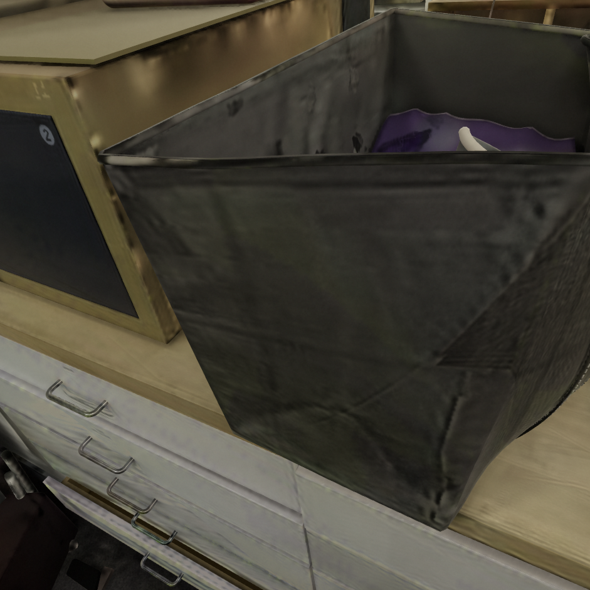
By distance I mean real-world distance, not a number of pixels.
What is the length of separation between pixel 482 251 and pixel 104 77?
0.358 metres

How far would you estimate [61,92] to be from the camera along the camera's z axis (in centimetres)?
38.0

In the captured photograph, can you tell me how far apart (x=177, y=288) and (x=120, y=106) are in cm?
21.4

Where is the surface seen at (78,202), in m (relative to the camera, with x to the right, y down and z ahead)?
(-0.229, -0.097, 0.470)

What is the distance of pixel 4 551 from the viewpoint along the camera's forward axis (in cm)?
104.1

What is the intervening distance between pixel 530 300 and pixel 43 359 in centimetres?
68.2

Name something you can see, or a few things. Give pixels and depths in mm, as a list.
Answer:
- drawer (237,543): 762 mm
- dark grey fabric bin (476,313): 267 mm

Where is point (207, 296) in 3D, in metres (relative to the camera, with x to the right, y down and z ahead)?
(-0.063, 0.001, 0.320)

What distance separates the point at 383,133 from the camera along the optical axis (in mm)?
549

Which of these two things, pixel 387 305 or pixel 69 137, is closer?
pixel 387 305

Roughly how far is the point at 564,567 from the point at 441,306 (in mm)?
269

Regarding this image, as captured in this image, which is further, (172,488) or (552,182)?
(172,488)

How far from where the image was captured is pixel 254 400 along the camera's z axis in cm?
39.3

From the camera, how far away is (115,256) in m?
0.502

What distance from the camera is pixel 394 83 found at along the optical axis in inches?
21.84

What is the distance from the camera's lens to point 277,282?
0.961ft

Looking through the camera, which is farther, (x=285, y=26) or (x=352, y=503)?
(x=285, y=26)

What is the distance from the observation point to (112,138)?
42.2cm
